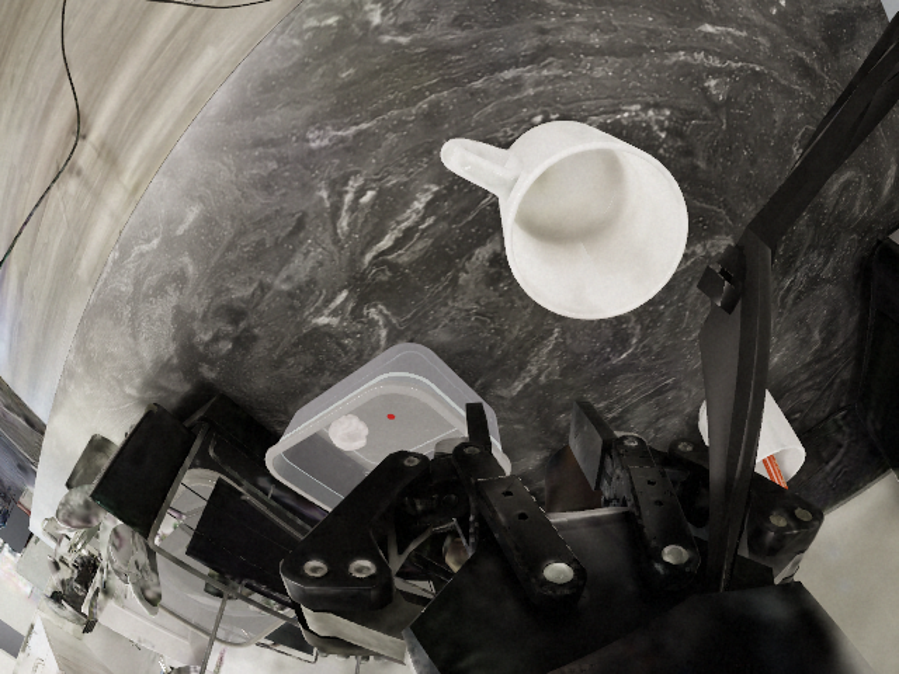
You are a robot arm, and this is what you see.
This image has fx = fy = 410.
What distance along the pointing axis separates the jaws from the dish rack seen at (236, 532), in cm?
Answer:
Around 9.5 cm to go.
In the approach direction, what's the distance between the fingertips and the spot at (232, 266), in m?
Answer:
Estimated 0.122 m.
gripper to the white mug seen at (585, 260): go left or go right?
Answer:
My answer: right.
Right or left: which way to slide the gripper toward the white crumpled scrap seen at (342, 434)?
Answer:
For the white crumpled scrap seen at (342, 434), it's left.
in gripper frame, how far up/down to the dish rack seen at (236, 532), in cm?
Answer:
The TCP, moving up or down in gripper coordinates to center on the dish rack seen at (236, 532), needs to go 16.8 cm down.
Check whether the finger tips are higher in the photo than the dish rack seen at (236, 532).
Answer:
Yes.
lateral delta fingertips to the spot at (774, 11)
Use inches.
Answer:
6.6 in to the right to line up with the spot at (774, 11).
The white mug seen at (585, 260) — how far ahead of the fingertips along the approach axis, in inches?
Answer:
It's 2.5 in.
